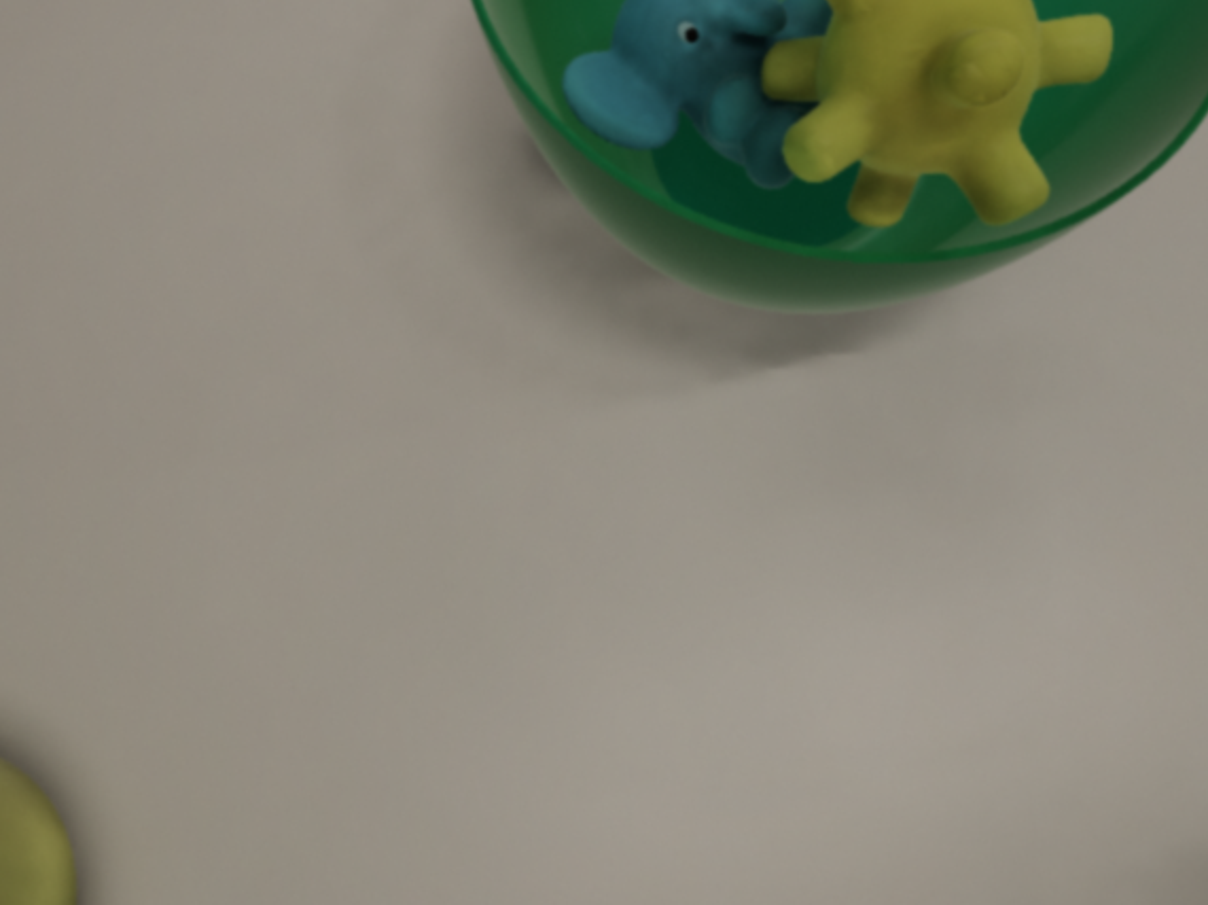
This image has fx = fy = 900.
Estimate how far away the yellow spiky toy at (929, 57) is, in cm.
18.9
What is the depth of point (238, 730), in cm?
20.4
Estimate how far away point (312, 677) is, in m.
0.208
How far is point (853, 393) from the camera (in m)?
0.231
